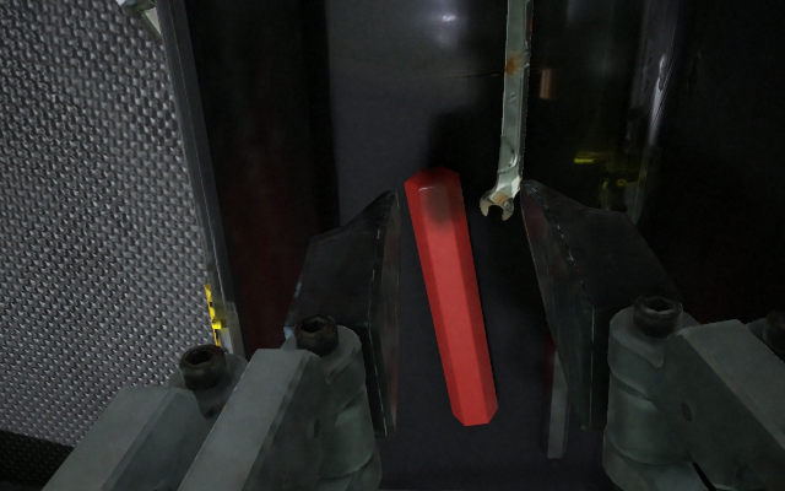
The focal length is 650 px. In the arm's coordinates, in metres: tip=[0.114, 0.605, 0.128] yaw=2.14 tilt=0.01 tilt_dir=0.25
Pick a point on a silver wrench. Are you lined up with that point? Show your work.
Silver wrench: at (518, 111)
Where the gripper would land: (440, 49)
Error right in the picture: about 0.032 m
Error up in the picture: about -0.029 m
Picture right, in the arm's axes = (cos(yaw), sin(yaw)) = (cos(2.14), sin(2.14)) = (-0.539, 0.842)
Picture up, in the arm's axes = (-sin(yaw), cos(yaw)) = (-0.842, -0.539)
Move = error right * picture right + error up * picture up = 0.032 * (-0.539, 0.842) + (-0.029) * (-0.842, -0.539) = (0.007, 0.043) m
Goal = tip + move = (0.114, 0.605) + (0.007, 0.043) = (0.121, 0.648) m
Length of the move = sqrt(0.007^2 + 0.043^2) = 0.044 m
Lined up (within 0.02 m)? 0.044 >= 0.02, so no
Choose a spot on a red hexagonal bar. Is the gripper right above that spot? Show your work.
Red hexagonal bar: at (454, 260)
Where the gripper would land: (440, 49)
Error right in the picture: about -0.001 m
Error up in the picture: about -0.090 m
Picture right, in the arm's axes = (cos(yaw), sin(yaw)) = (cos(2.14), sin(2.14)) = (-0.539, 0.842)
Picture up, in the arm's axes = (-sin(yaw), cos(yaw)) = (-0.842, -0.539)
Move = error right * picture right + error up * picture up = -0.001 * (-0.539, 0.842) + (-0.090) * (-0.842, -0.539) = (0.076, 0.048) m
Goal = tip + move = (0.114, 0.605) + (0.076, 0.048) = (0.190, 0.653) m
Length of the move = sqrt(0.076^2 + 0.048^2) = 0.090 m
Lined up (within 0.02 m)? 0.090 >= 0.02, so no
